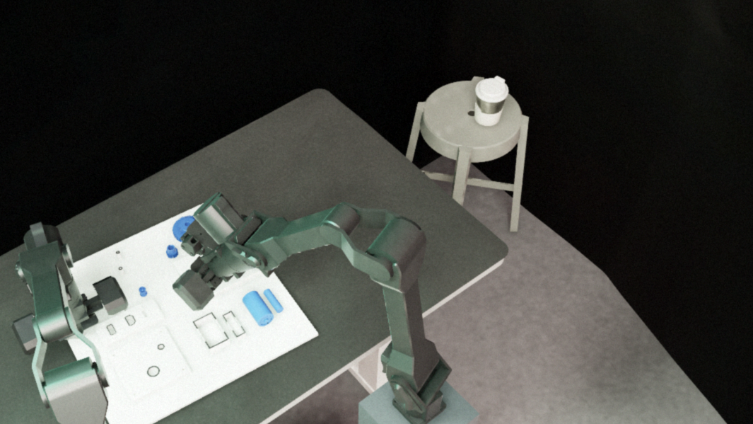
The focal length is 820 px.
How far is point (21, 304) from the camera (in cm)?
151.3
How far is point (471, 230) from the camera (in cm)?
156.8
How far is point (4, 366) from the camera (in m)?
1.437
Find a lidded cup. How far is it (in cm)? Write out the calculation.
Pixel: (492, 107)
Edge pixels: (491, 125), (492, 77)
Span in the image = √((492 - 491)² + (125 - 77)²) = 48 px
True span ≈ 13.1 cm
Depth = focal length · true span / span in the image = 820 · 13.1 / 48 = 223.8 cm
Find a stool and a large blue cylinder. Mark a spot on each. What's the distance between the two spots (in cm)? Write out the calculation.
Stool: pixel (462, 142), depth ≈ 226.2 cm
Large blue cylinder: pixel (259, 313), depth ≈ 143.3 cm
Offset in the image plane ≈ 67.9 cm
Depth offset = 226.2 - 143.3 = 82.9 cm
Straight-line distance = √(offset in the image plane² + depth offset²) = √(67.9² + 82.9²) = 107.2 cm
